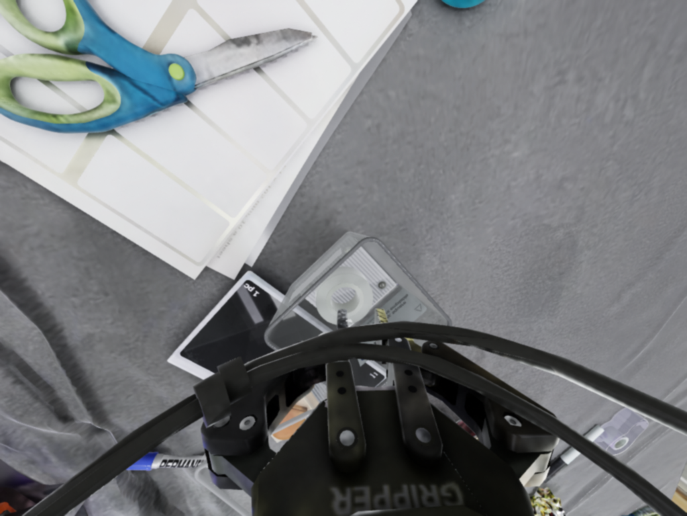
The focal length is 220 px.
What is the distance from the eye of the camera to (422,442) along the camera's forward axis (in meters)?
0.071

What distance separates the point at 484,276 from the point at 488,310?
46 millimetres

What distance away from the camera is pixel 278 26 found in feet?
0.498

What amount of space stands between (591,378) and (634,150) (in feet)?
1.064

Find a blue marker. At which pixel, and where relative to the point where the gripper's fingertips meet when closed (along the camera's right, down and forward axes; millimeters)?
[194, 462], offset (-186, 187, 81)

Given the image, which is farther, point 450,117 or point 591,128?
point 591,128

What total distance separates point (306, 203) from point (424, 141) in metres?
0.117

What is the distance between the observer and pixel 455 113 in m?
0.191

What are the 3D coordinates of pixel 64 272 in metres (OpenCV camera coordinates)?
(-0.235, 0.012, 0.186)

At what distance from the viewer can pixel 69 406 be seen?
0.216 metres

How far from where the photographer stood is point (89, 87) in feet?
0.483

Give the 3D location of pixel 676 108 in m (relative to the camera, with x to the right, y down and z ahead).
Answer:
(0.331, -0.148, 0.219)

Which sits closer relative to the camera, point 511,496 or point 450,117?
point 511,496

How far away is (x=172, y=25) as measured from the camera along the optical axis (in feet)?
0.472

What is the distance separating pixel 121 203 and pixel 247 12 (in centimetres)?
16.4

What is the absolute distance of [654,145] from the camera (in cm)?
22.9

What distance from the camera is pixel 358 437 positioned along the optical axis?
72 mm

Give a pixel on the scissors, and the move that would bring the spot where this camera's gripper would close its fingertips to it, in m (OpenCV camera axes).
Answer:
(135, 82), offset (-0.147, -0.162, -0.033)

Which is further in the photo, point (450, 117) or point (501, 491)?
point (450, 117)
